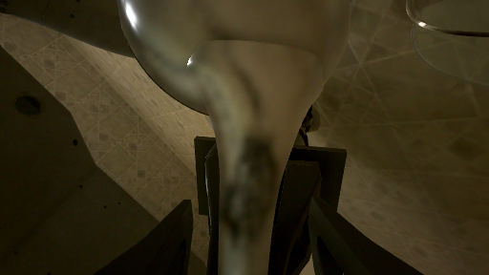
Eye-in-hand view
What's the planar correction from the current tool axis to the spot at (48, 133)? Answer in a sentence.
To line the gripper up with the spot at (48, 133) in its own frame, it should move 23.5 centimetres to the left and 8.1 centimetres down.
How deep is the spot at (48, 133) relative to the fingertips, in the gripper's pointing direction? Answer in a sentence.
The forward offset of the spot at (48, 133) from the gripper's fingertips along the gripper's axis is 20.6 centimetres.
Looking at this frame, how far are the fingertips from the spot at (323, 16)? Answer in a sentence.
The spot at (323, 16) lies roughly 7.7 centimetres from the fingertips.
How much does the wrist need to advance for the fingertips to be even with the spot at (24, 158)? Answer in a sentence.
The approach depth from the fingertips to the spot at (24, 158) is about 17.4 centimetres.
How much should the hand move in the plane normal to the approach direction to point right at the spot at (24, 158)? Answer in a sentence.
To line the gripper up with the spot at (24, 158) in its own frame, it should move 24.6 centimetres to the left and 9.4 centimetres down.
